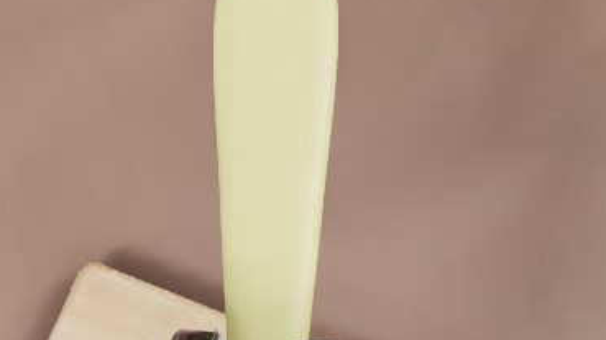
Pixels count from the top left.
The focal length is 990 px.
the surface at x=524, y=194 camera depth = 329 millimetres
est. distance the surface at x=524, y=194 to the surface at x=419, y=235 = 38 millimetres
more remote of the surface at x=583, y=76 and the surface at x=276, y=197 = the surface at x=583, y=76
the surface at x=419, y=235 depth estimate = 328 millimetres
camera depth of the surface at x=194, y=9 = 347 millimetres
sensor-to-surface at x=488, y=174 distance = 331 millimetres
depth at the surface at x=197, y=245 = 330 millimetres
